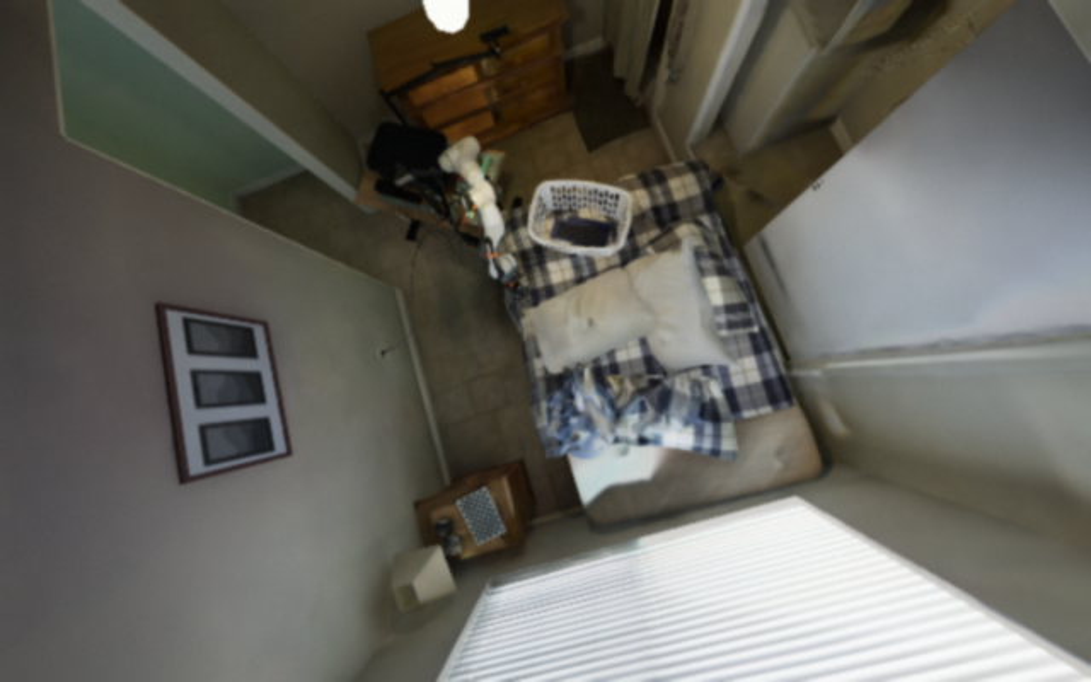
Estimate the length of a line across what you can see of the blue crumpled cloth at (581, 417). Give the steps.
True size ~ 57.2 cm
Edge pixels: (581, 363), (581, 458)
Size in the image = 458 - 363 = 95 px
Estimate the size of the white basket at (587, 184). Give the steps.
True size ~ 60.8 cm
Edge pixels: (530, 209), (630, 226)
Size in the image = sqrt((630 - 530)**2 + (226 - 209)**2) = 101 px
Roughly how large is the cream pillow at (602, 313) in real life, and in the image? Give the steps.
True size ~ 67.4 cm
Edge pixels: (539, 342), (640, 297)
Size in the image = sqrt((640 - 539)**2 + (342 - 297)**2) = 111 px
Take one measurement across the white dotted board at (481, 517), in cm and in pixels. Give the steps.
True size ~ 30.1 cm
Edge pixels: (470, 493), (492, 538)
Size in the image = sqrt((492 - 470)**2 + (538 - 493)**2) = 50 px
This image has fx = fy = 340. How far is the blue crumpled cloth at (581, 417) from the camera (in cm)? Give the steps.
Distance = focal length * true size / size in the image = 340 * 57.2 / 95 = 204.7 cm
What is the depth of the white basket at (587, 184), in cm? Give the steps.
Distance = focal length * true size / size in the image = 340 * 60.8 / 101 = 204.7 cm
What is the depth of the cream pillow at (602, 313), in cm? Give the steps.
Distance = focal length * true size / size in the image = 340 * 67.4 / 111 = 206.5 cm
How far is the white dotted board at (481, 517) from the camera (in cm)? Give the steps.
Distance = focal length * true size / size in the image = 340 * 30.1 / 50 = 204.7 cm
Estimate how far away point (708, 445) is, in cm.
184.5
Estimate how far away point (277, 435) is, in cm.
150.3
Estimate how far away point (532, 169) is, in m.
3.069
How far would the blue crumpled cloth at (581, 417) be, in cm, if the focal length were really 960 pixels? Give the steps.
Distance = focal length * true size / size in the image = 960 * 57.2 / 95 = 578.0 cm
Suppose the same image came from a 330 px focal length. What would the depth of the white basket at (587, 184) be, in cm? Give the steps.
Distance = focal length * true size / size in the image = 330 * 60.8 / 101 = 198.7 cm
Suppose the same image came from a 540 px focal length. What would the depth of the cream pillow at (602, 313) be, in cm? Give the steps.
Distance = focal length * true size / size in the image = 540 * 67.4 / 111 = 327.9 cm
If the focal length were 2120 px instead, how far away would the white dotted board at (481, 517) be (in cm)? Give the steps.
Distance = focal length * true size / size in the image = 2120 * 30.1 / 50 = 1276.2 cm
